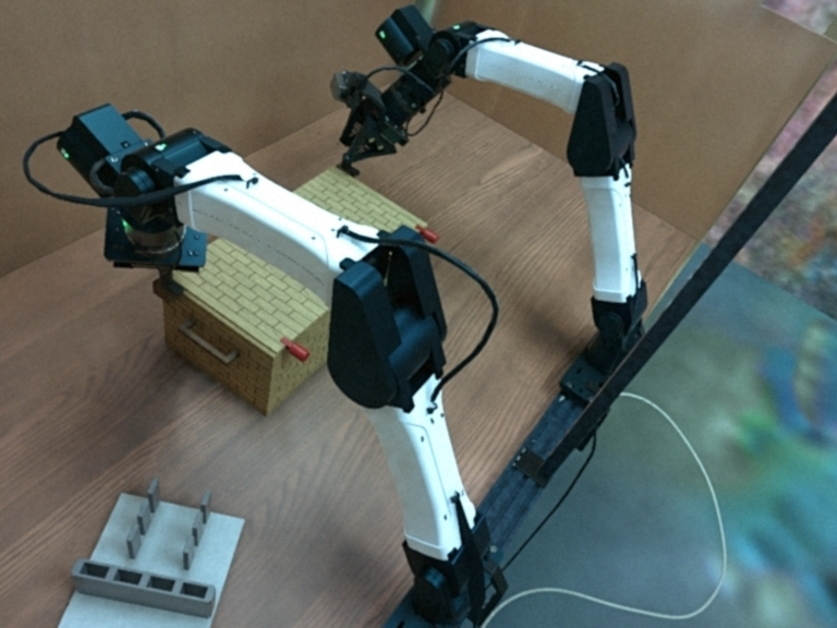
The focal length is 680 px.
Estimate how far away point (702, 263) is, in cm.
64.6
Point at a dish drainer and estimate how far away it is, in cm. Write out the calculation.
Pixel: (142, 556)
Edges: (95, 549), (225, 580)
Apparent size = √((225 − 95)² + (580 − 549)²) = 134 px
Physical size ≈ 14.8 cm
Distance from the camera = focal length × physical size / apparent size = 680 × 14.8 / 134 = 75.1 cm
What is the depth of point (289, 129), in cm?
135.9
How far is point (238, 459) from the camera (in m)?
0.88
